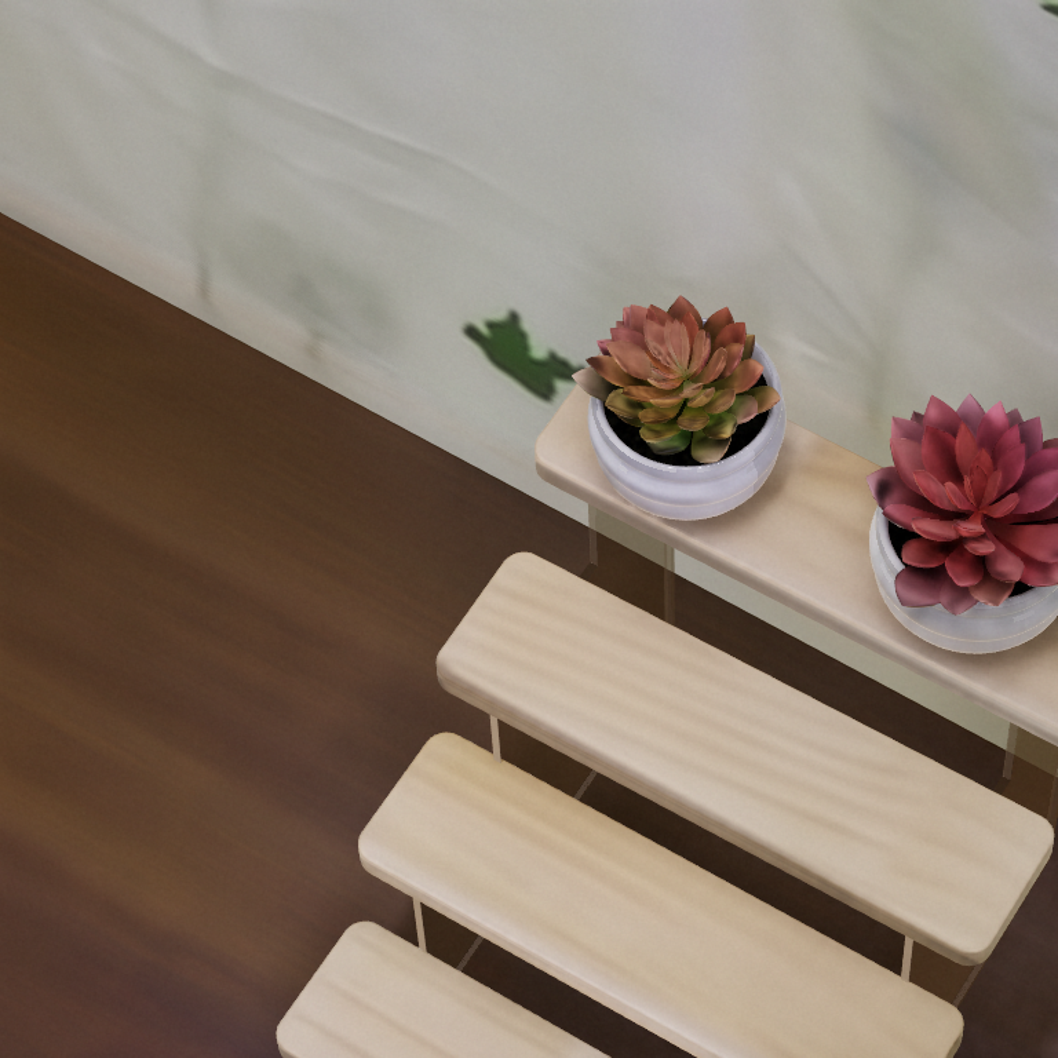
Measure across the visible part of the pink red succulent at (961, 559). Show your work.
Actual size ≈ 7.5 cm
Endpoints: (961, 402), (961, 652)
Apparent size = 652 - 402 = 250 px
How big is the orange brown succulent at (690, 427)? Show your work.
Actual size ≈ 6.8 cm
Endpoints: (655, 305), (716, 516)
Apparent size = sqrt((716 - 655)^2 + (516 - 305)^2) = 220 px
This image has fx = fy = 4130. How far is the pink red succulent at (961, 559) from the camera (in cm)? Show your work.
Depth = focal length * actual size / apparent size = 4130 * 7.5 / 250 = 123.9 cm
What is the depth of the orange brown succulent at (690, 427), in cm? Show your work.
Depth = focal length * actual size / apparent size = 4130 * 6.8 / 220 = 127.7 cm
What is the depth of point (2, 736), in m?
1.468
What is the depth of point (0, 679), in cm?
148.0
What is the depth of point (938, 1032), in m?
1.288
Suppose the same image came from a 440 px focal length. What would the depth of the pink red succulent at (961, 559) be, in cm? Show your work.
Depth = focal length * actual size / apparent size = 440 * 7.5 / 250 = 13.2 cm
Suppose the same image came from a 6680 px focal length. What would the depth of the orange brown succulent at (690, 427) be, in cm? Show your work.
Depth = focal length * actual size / apparent size = 6680 * 6.8 / 220 = 206.5 cm
